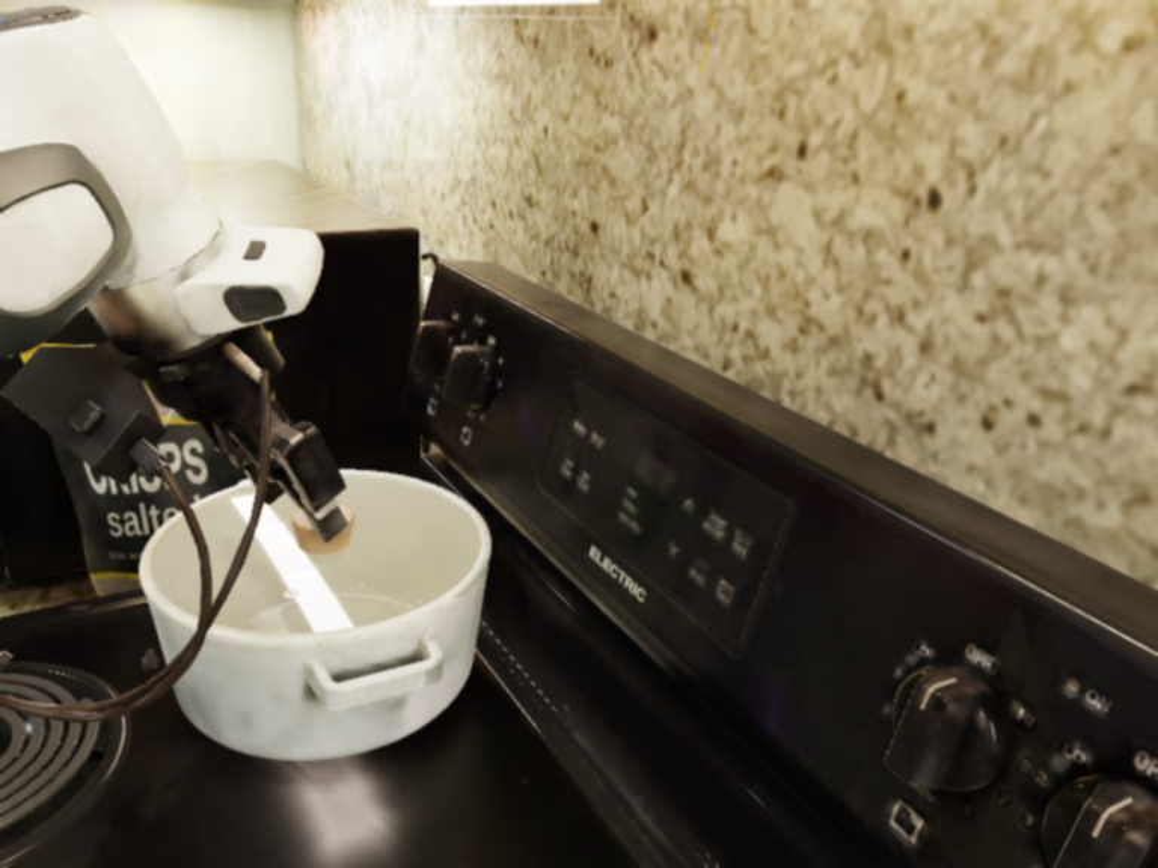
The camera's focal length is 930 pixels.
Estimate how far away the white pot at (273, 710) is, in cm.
62.7
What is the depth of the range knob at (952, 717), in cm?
38.2
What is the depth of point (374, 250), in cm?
97.8
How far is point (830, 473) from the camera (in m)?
0.463
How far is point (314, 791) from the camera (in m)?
0.623
